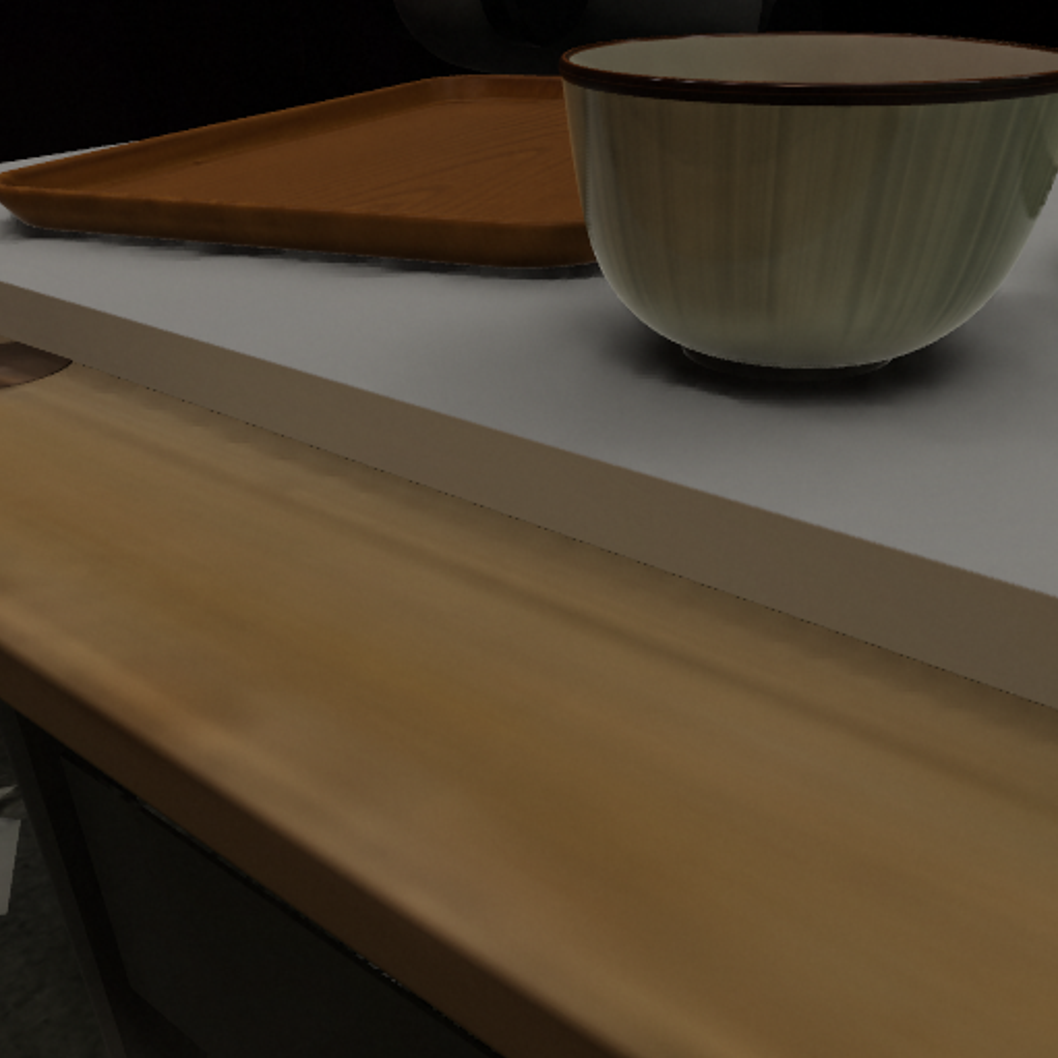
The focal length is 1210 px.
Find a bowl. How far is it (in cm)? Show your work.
Pixel: (690, 220)
Edges: (581, 206), (1043, 206)
Size in the image = 1043 - 581 = 462 px
Physical size ≈ 9.5 cm
Depth = focal length · physical size / size in the image = 1210 · 9.5 / 462 = 24.9 cm
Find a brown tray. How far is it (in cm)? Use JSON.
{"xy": [497, 162], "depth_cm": 52.7}
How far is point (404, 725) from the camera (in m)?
0.20
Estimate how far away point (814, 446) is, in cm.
24.4
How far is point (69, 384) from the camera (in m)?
0.36
